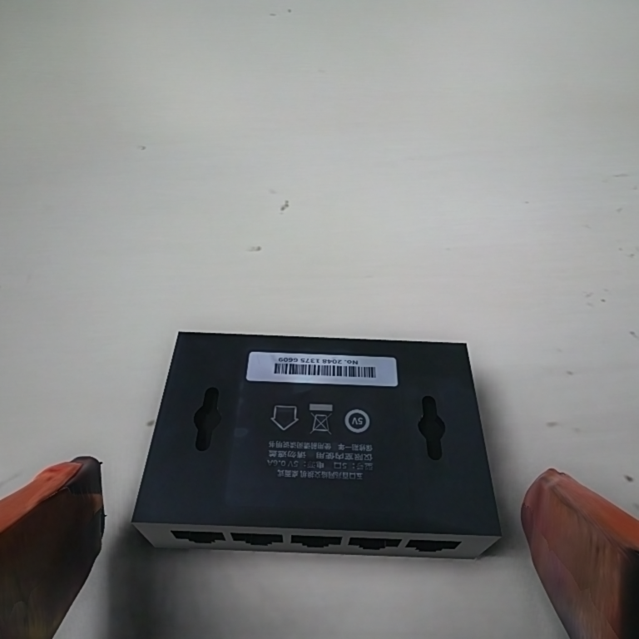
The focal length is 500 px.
Query: For this image, determine the depth of the black network box at (x=352, y=425).
Result: 12.5 cm
Query: Could you tell me how far apart the black network box at (x=352, y=425) and the spot at pixel (x=294, y=492) really are?
Result: 2.2 cm
Query: How far away does the spot at pixel (x=545, y=195) sit from the point where this was shot?
Result: 22.0 cm
